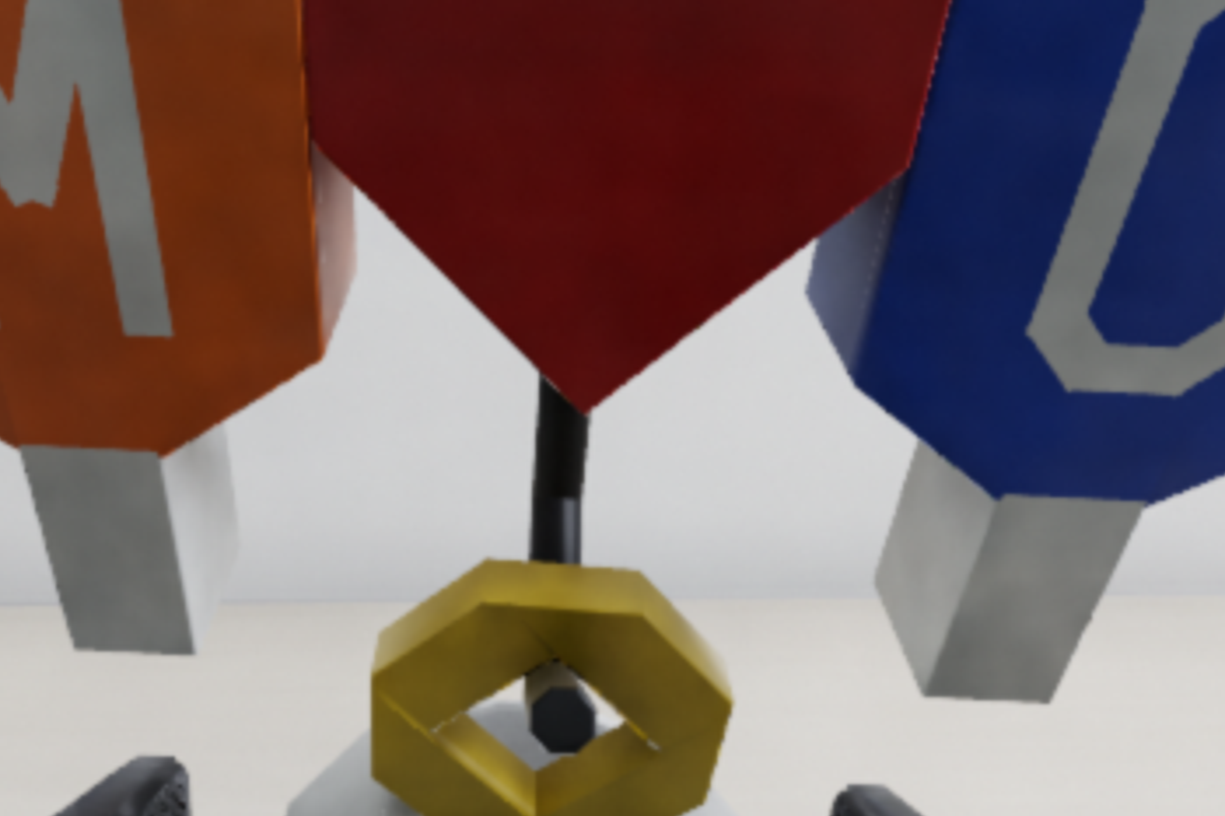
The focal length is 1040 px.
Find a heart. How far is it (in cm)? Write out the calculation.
Position in the image: (572, 75)
Edge pixels: (308, 66), (927, 87)
Size in pixels = sqrt((927 - 308)**2 + (87 - 66)**2) = 619 px
Actual size ~ 3.3 cm
Depth = focal length * actual size / size in pixels = 1040 * 3.3 / 619 = 5.5 cm
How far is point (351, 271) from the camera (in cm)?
7.5
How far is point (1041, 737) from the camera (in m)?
0.416
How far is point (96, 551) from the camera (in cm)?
7.5
